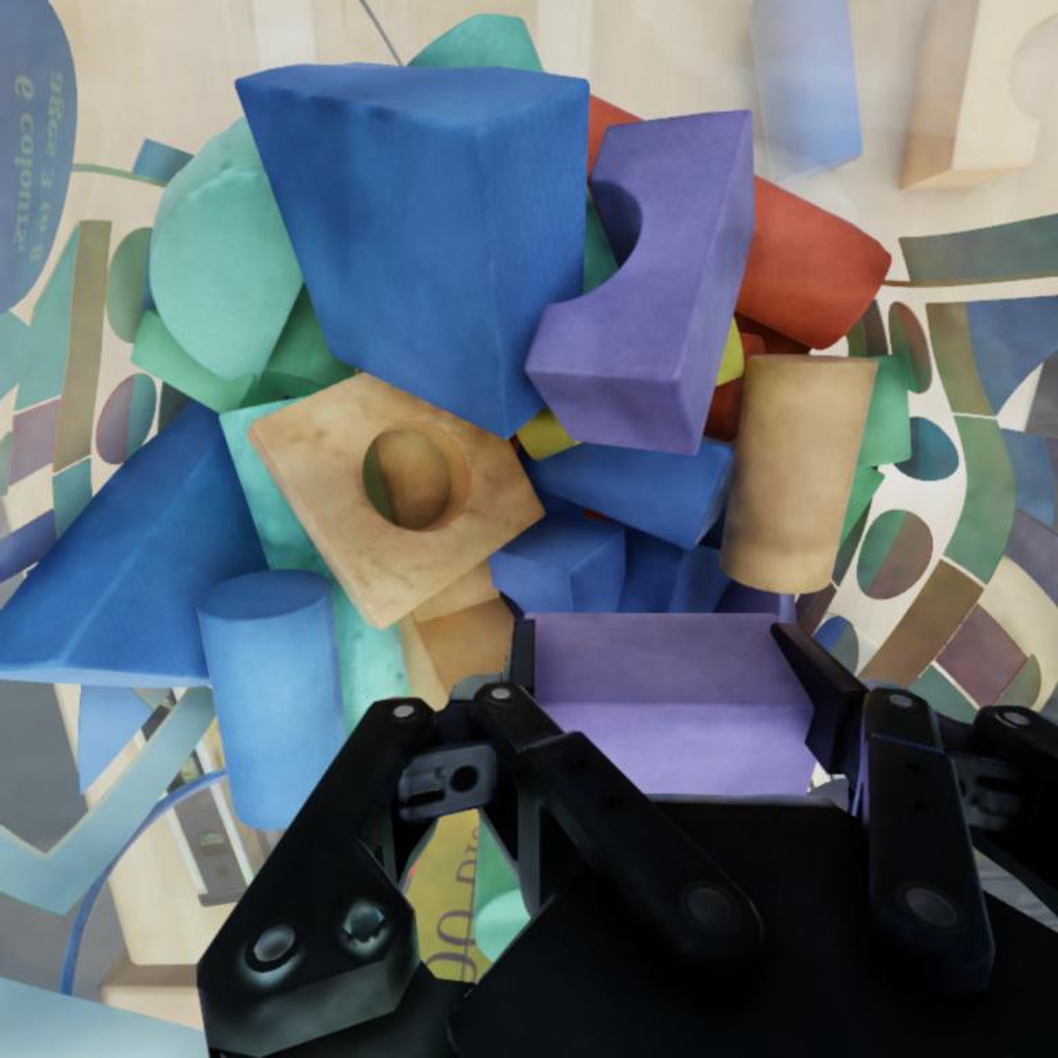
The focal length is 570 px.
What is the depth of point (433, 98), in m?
0.11
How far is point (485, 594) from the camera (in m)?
0.22
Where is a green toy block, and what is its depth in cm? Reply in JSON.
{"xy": [204, 243], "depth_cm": 15.3}
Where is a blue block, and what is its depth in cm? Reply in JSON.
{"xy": [445, 190], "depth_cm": 11.3}
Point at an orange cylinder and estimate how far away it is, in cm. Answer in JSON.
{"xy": [809, 409], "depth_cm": 17.2}
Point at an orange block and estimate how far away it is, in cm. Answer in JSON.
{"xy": [368, 569], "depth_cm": 17.8}
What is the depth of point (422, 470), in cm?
20.7
